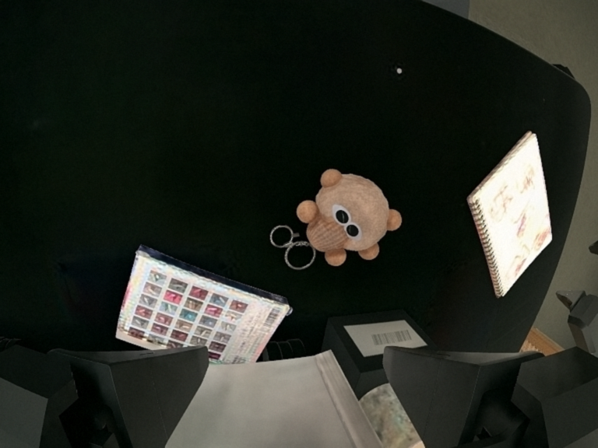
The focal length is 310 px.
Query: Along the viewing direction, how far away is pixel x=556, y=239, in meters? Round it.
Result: ~0.43 meters
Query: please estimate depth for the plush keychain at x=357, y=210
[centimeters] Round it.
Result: ~23 centimeters
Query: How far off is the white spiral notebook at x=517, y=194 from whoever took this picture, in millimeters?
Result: ~339 millimeters
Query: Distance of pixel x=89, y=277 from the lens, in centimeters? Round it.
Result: ~24 centimeters
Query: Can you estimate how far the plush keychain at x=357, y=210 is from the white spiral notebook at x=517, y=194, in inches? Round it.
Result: ~11 inches
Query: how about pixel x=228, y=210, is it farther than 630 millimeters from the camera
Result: nope
